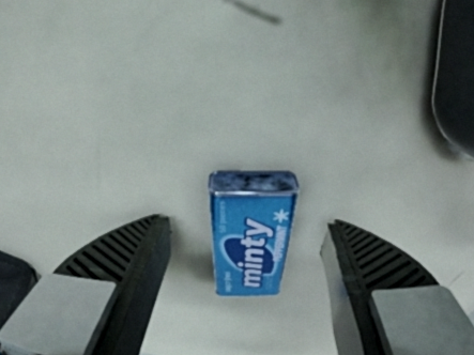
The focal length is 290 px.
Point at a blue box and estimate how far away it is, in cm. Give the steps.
Position in the image: (265, 226)
Edges: (210, 233), (291, 233)
Size in the image = 291 - 210 = 81 px
Real size ≈ 3.8 cm
Depth = focal length · real size / size in the image = 290 · 3.8 / 81 = 13.6 cm
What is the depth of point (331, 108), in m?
0.116
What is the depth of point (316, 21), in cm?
9.7
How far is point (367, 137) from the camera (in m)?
0.124
